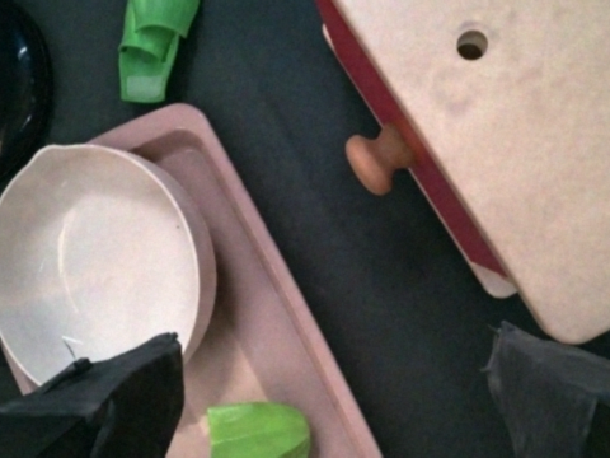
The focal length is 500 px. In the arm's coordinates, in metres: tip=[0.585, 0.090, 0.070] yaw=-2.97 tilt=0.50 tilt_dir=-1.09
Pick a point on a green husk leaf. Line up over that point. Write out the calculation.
Green husk leaf: pixel (140, 80)
Going straight down, the gripper lands at: (378, 272)
Offset right in the image ≈ -0.117 m
Offset up in the image ≈ 0.093 m
Image right, in the arm's axes = (cos(yaw), sin(yaw)) = (cos(-2.97), sin(-2.97)) = (-0.985, -0.171)
Image up, in the arm's axes = (-sin(yaw), cos(yaw)) = (0.171, -0.985)
Move = offset right · image right + offset up · image up = -0.117 · (-0.985, -0.171) + 0.093 · (0.171, -0.985) = (0.131, -0.072) m
Target = tip + move = (0.585, 0.090) + (0.131, -0.072) = (0.716, 0.018) m
Distance to move = √(0.131² + (-0.072)²) = 0.149 m
Lined up before moving (within 0.02 m)? 0.149 ≥ 0.02, so no
